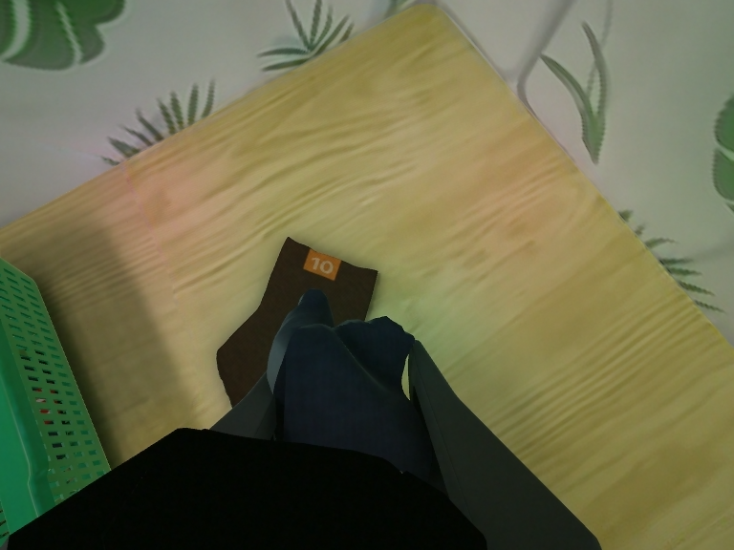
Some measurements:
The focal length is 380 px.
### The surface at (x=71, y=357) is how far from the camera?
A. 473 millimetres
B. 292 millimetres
B

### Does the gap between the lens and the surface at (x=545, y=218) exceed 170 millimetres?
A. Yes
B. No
A

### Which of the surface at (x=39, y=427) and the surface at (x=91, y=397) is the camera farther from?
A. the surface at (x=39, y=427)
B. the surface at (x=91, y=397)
B

